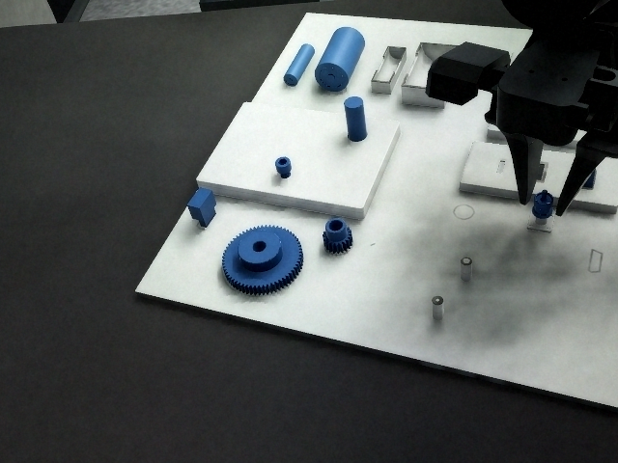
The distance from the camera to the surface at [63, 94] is 79 centimetres.
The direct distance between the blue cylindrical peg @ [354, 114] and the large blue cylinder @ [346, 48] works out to 11 centimetres.
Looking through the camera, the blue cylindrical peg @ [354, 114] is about 62 centimetres away.
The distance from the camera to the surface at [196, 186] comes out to 67 centimetres.
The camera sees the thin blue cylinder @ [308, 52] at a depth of 74 centimetres.
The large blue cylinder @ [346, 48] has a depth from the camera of 71 centimetres.
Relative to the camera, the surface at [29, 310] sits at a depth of 60 centimetres.
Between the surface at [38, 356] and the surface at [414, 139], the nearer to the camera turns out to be the surface at [38, 356].
